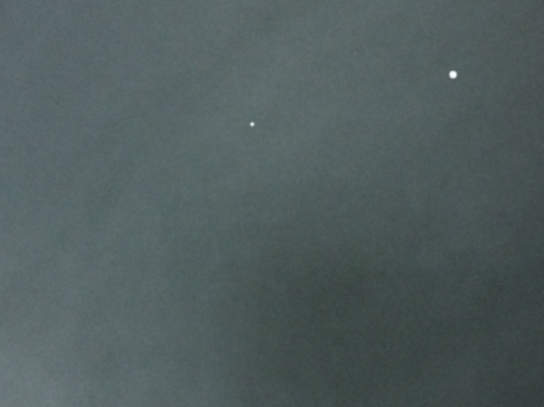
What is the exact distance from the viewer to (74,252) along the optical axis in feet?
0.533

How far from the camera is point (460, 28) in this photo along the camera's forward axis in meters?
0.157

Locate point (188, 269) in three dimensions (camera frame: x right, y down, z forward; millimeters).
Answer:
(-12, 10, 162)

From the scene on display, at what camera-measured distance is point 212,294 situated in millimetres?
162

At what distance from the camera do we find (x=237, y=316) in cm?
16.3

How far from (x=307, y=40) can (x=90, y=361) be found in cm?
5.6

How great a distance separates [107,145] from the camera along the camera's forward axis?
0.160 metres

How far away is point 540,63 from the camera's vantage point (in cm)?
15.7

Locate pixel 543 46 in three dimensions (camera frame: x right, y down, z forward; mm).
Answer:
(38, -22, 157)

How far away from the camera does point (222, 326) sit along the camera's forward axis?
6.41 inches

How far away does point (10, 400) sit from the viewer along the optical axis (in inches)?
6.50

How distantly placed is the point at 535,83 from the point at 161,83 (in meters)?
0.052

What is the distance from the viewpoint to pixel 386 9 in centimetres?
15.7

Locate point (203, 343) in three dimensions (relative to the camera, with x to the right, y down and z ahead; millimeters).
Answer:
(-10, 21, 163)
